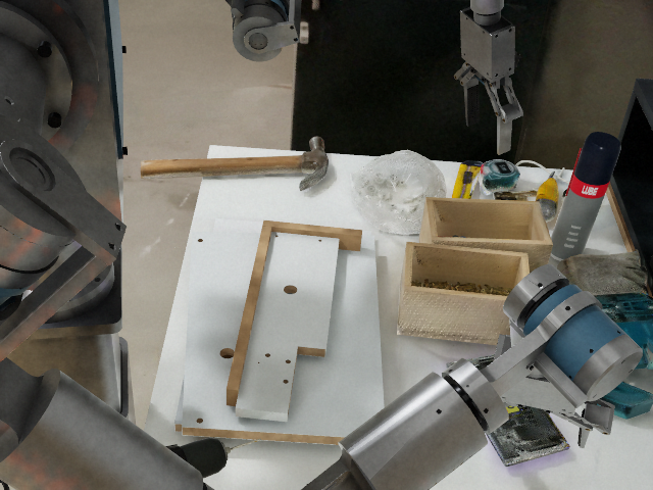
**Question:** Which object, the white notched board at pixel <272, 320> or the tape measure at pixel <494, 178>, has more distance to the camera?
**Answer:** the tape measure

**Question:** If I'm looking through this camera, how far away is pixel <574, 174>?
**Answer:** ~138 cm

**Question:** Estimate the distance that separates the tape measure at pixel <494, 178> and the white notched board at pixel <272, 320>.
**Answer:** ~50 cm

